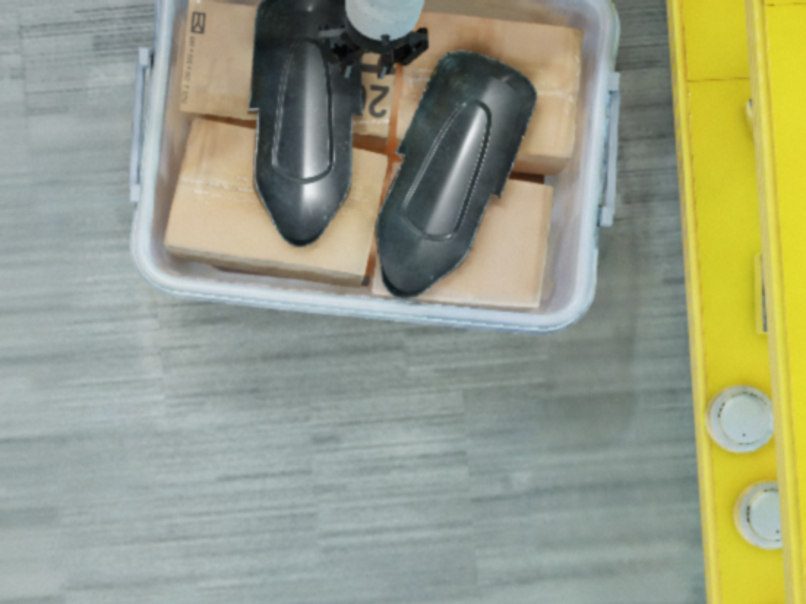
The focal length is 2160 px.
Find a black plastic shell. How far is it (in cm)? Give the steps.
Position in the image: (483, 92)
Edges: (398, 298), (494, 59)
Apparent span = sqrt((494 - 398)**2 + (298 - 59)**2) = 258 px
Physical span ~ 32.7 cm
Depth = focal length * physical span / apparent span = 2160 * 32.7 / 258 = 273.8 cm
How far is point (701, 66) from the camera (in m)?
3.068
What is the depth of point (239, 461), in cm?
326.4
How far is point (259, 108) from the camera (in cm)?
268.7
